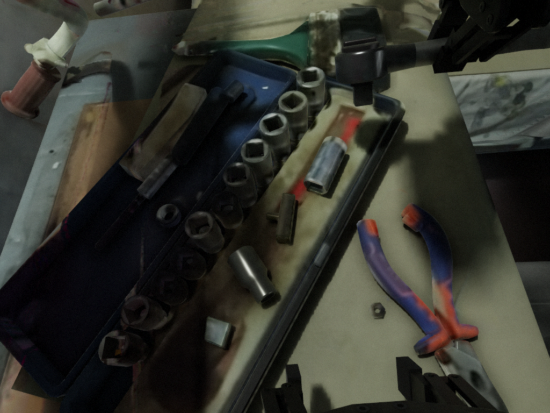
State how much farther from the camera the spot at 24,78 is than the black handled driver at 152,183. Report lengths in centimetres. 9.9
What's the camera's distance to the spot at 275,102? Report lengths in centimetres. 32.4
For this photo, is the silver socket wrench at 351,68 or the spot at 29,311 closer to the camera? silver socket wrench at 351,68
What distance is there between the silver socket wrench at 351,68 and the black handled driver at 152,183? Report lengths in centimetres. 18.4
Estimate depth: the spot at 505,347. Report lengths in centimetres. 23.1
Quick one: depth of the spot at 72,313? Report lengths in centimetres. 26.3
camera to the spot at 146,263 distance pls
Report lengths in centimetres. 27.6
